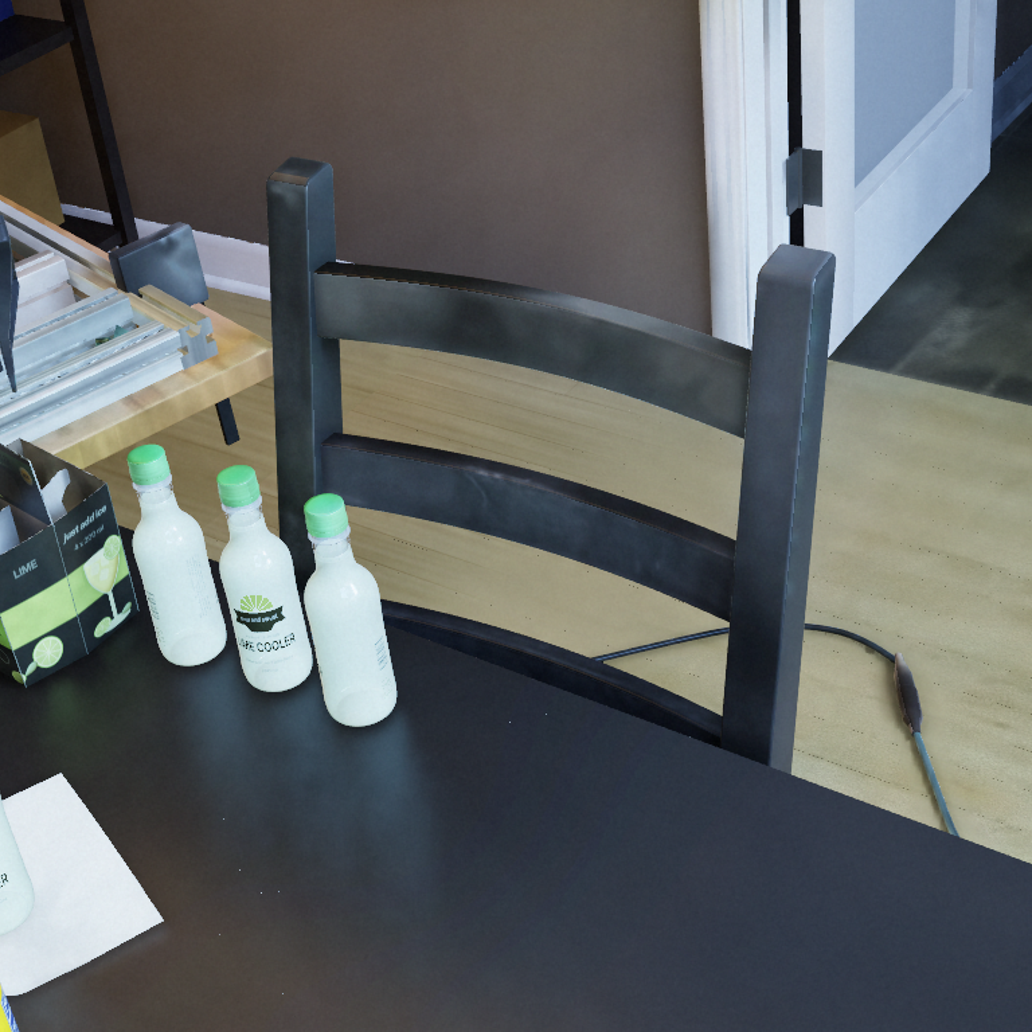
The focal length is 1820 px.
The estimated width of the green capped bottle at (362, 665) is 4.6 cm.
From the lens, the black chair at (763, 573) is about 111.1 cm away.
The green capped bottle at (362, 665) sits 116.4 cm from the camera.
